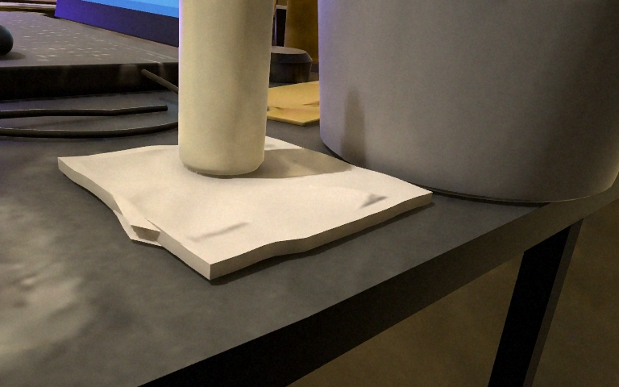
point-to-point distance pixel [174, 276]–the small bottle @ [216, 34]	89 millimeters
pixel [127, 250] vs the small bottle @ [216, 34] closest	Pixel [127, 250]
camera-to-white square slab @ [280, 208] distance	184 millimeters
